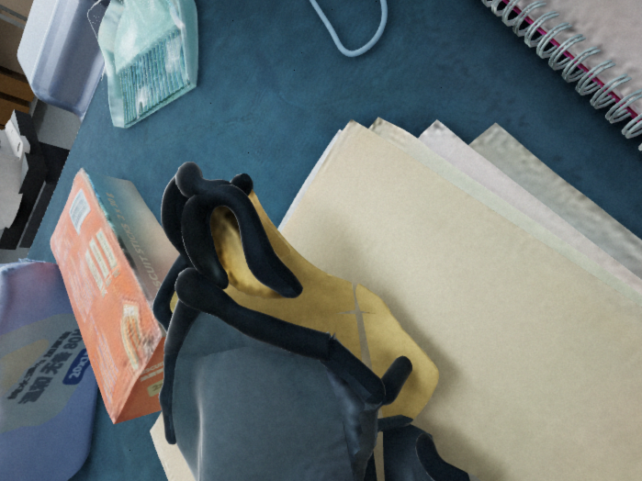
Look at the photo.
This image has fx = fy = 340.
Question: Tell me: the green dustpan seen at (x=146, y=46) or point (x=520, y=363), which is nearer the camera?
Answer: point (x=520, y=363)

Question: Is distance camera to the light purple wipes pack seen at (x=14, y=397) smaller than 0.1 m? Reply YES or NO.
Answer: NO

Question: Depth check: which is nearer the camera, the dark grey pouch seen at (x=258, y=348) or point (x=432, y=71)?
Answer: the dark grey pouch seen at (x=258, y=348)

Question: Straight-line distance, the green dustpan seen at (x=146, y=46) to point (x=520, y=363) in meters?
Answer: approx. 0.403 m

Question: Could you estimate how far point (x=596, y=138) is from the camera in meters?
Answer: approx. 0.139 m

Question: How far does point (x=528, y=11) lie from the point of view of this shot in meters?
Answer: approx. 0.146 m

